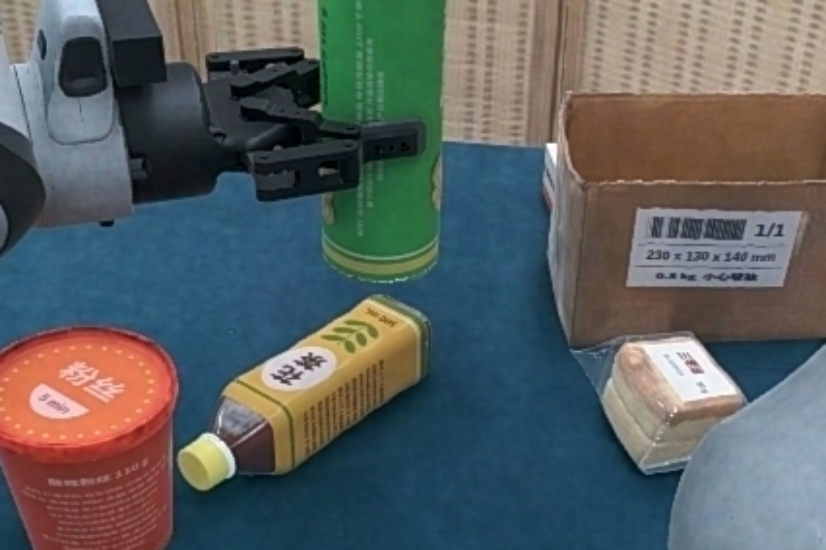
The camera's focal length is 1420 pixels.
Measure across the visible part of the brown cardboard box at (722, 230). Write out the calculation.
True size ≈ 20.2 cm
Endpoints: (722, 91), (722, 340)
Apparent size = 340 − 91 = 249 px
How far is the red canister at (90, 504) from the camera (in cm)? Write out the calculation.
True size ≈ 8.9 cm
Endpoints: (21, 516), (172, 490)
Apparent size = √((172 − 21)² + (516 − 490)²) = 153 px
Distance from the camera = focal length × true size / apparent size = 1420 × 8.9 / 153 = 82.6 cm
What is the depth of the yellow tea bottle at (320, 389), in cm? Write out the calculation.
True size ≈ 6.7 cm
Endpoints: (291, 348), (347, 427)
Apparent size = √((347 − 291)² + (427 − 348)²) = 97 px
Distance from the camera = focal length × true size / apparent size = 1420 × 6.7 / 97 = 98.1 cm
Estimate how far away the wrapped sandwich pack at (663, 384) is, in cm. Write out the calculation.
True size ≈ 8.6 cm
Endpoints: (609, 421), (709, 354)
Apparent size = √((709 − 609)² + (421 − 354)²) = 120 px
Distance from the camera = focal length × true size / apparent size = 1420 × 8.6 / 120 = 101.8 cm
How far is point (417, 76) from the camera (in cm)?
79.9
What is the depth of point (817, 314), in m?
1.116
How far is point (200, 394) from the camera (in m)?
1.027
